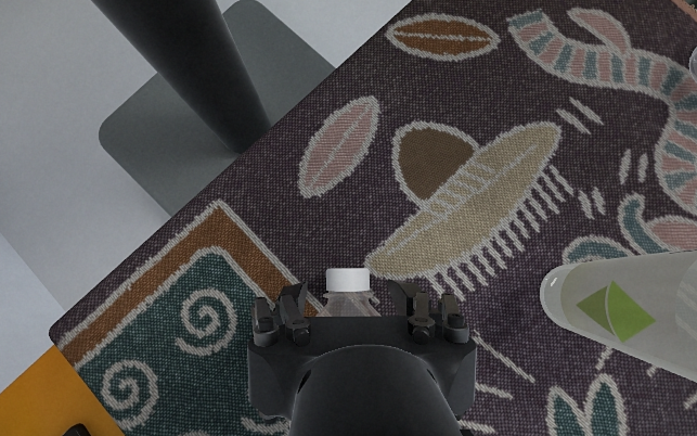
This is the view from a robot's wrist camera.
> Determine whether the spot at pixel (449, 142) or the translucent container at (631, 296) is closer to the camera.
The translucent container at (631, 296)
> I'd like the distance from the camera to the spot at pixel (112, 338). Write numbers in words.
Two hundred thirty-eight millimetres
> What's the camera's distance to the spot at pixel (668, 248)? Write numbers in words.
Two hundred seventy-eight millimetres
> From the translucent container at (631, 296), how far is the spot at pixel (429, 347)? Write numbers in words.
One hundred forty-five millimetres
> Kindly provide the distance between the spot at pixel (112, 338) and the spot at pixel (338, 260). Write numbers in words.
Two hundred six millimetres
